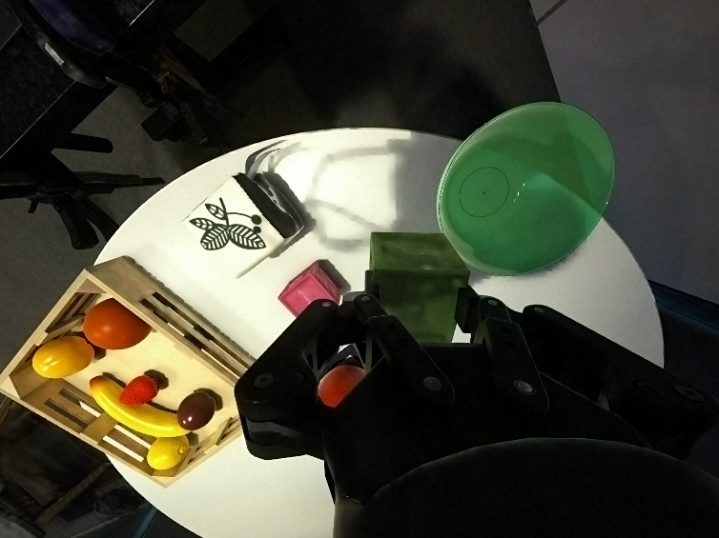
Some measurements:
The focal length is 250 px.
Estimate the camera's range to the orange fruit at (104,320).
301 mm
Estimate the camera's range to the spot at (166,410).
437 mm
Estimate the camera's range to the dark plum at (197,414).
385 mm
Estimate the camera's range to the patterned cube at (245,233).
247 mm
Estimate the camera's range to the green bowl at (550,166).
268 mm
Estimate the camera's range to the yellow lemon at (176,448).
420 mm
